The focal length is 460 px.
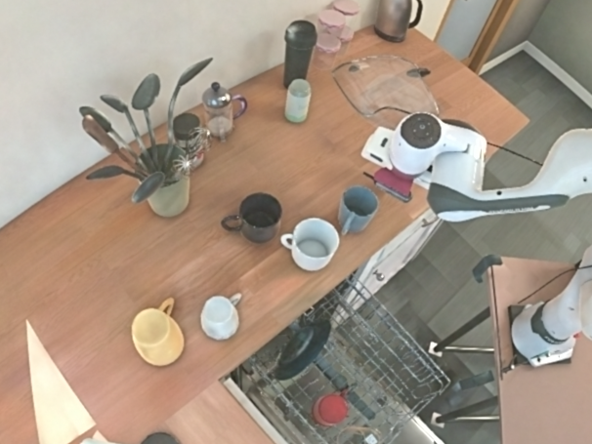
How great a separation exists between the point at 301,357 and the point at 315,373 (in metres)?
0.556

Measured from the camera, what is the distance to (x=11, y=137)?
879 mm

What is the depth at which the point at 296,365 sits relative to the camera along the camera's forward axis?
3.535ft

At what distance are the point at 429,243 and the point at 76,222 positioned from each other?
167.5 centimetres

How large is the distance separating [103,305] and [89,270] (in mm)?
98

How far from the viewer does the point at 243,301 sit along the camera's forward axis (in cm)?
100.8

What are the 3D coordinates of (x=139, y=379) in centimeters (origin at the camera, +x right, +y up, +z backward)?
(-33.6, -32.7, -89.2)

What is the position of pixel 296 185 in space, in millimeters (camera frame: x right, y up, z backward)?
(1, 93, -1181)

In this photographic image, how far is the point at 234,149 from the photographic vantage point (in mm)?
1219

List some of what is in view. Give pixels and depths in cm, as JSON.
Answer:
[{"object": "black mug", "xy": [263, 220], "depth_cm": 111.0}, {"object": "clear kitchenware", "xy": [401, 82], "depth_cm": 133.2}, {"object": "dishwasher rack", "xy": [320, 365], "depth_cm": 123.6}, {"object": "brown wooden spoon", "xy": [109, 142], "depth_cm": 89.5}, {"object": "french press", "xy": [217, 127], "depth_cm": 118.7}]

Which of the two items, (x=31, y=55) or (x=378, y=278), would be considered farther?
(x=378, y=278)

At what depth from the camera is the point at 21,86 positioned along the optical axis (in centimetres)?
81.2

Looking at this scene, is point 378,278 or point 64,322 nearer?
point 64,322

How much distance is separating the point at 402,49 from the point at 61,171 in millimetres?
1192

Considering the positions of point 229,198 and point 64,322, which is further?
point 229,198

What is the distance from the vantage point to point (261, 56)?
1.322 meters

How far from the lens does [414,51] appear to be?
154.5 cm

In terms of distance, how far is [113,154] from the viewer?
3.850ft
